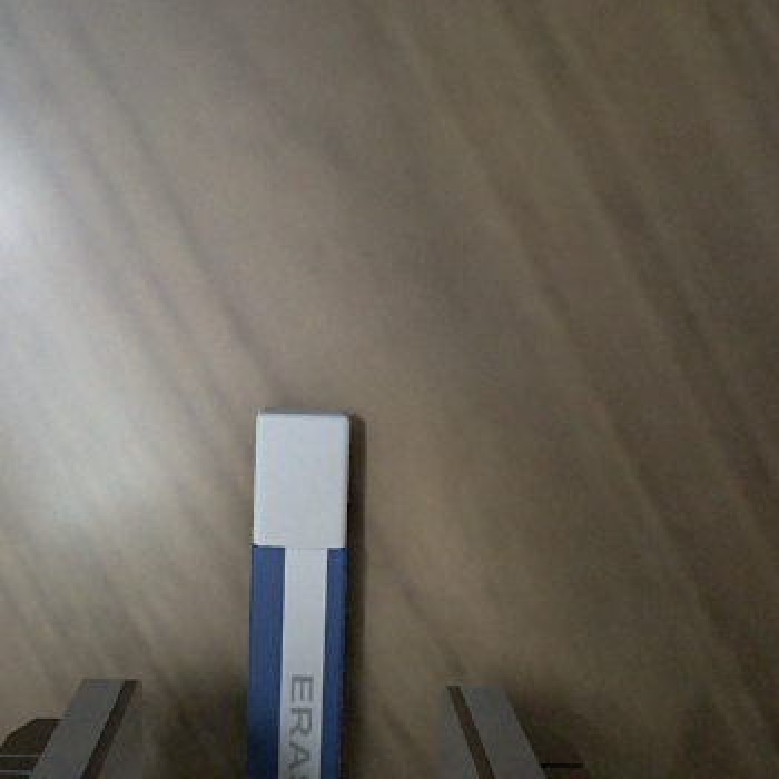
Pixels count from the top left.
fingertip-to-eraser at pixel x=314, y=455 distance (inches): 1.5
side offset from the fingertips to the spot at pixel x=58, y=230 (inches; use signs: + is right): -1.2
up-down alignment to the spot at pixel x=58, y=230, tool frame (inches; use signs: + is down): -2.5
